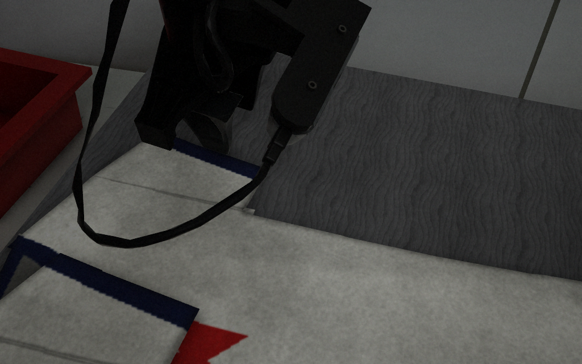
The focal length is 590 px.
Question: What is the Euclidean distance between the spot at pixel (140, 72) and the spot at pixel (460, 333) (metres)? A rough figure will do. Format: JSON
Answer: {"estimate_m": 0.49}

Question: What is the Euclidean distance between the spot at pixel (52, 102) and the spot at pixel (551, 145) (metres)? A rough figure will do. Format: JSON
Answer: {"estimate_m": 0.45}

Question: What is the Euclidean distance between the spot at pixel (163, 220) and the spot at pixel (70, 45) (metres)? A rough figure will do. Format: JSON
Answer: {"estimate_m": 0.39}

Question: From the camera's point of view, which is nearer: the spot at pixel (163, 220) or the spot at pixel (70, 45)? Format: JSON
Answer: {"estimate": "spot at pixel (163, 220)"}

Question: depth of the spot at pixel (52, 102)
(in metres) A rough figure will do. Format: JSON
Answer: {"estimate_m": 0.53}

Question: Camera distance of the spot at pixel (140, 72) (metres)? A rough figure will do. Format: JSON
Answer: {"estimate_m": 0.70}

